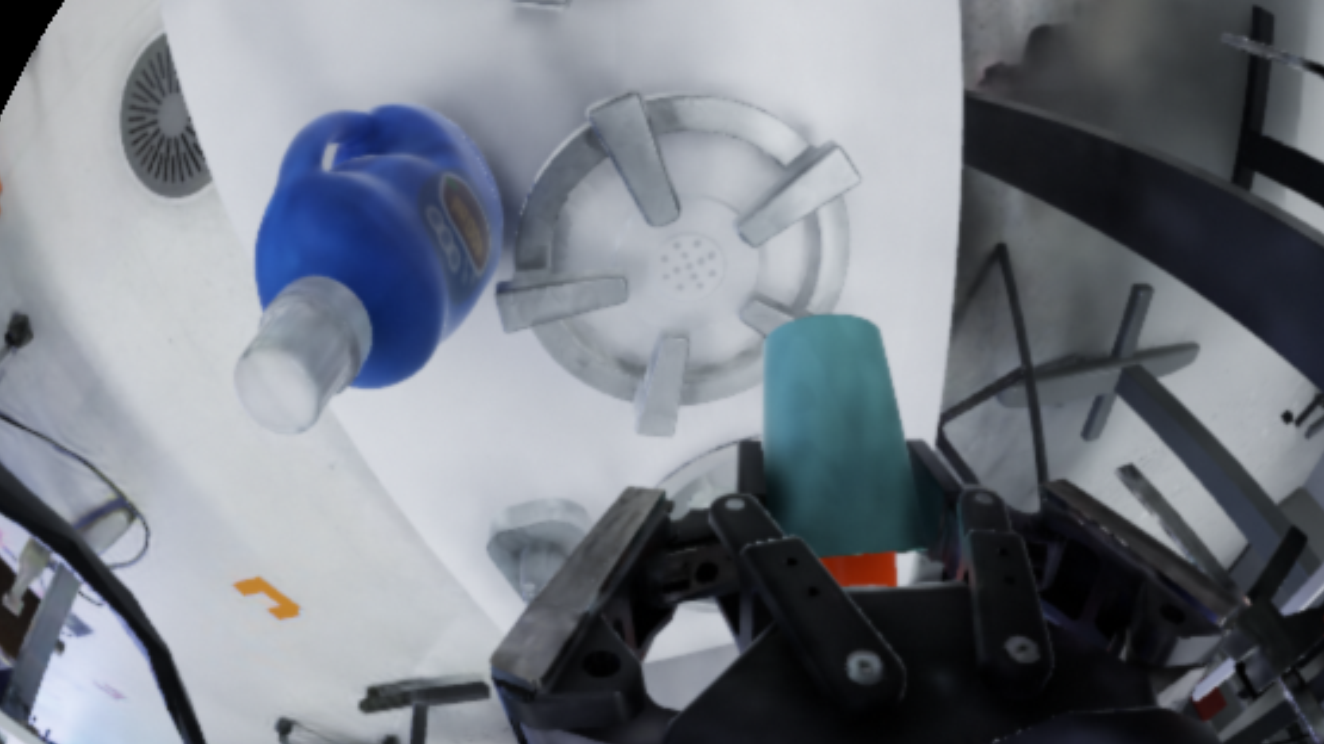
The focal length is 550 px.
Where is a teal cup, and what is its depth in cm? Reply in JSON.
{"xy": [819, 487], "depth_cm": 13.6}
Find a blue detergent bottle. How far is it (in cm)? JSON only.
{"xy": [418, 277], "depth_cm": 10.1}
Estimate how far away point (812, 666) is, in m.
0.075
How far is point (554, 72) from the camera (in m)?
0.151
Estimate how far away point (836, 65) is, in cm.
16.7
